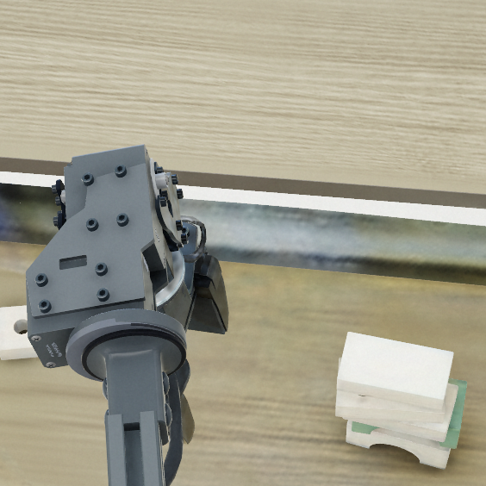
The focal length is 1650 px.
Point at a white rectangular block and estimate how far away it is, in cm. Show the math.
Location: (407, 362)
Edges: (341, 360), (448, 381)
Size in the image = √((448 - 341)² + (381 - 360)²) = 109 px
Actual size ≈ 5.8 cm
Distance from the camera = focal length · actual size / size in the image = 1650 · 5.8 / 109 = 87.8 cm
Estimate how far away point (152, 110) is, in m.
0.936
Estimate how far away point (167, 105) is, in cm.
93.7
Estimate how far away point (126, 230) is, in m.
0.652
